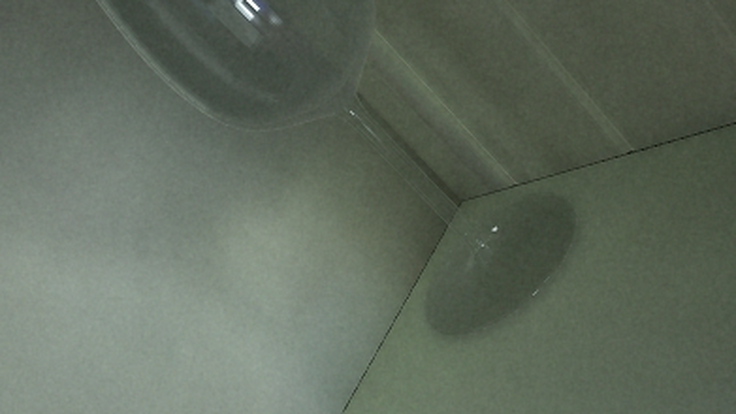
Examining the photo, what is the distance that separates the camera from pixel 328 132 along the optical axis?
0.430 metres

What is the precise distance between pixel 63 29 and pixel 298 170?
0.123 meters

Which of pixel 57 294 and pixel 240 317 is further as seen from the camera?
pixel 240 317

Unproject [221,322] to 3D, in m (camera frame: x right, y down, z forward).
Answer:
(-0.063, 0.050, 0.375)

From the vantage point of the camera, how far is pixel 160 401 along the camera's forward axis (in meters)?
0.353

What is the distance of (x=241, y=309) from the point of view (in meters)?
0.383

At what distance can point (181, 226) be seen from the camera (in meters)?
0.373

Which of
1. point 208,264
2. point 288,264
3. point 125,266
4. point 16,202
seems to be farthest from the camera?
point 288,264

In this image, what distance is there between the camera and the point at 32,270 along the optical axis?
332mm

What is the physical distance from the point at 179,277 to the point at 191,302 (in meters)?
0.011

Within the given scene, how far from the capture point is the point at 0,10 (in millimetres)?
343

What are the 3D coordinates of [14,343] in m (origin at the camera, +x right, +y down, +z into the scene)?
(-0.132, 0.051, 0.322)

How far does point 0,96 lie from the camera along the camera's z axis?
0.337 meters

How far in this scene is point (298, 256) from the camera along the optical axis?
1.330ft

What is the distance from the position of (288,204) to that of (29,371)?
139mm

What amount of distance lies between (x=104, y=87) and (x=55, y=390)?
0.125 m

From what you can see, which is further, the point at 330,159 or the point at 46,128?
the point at 330,159
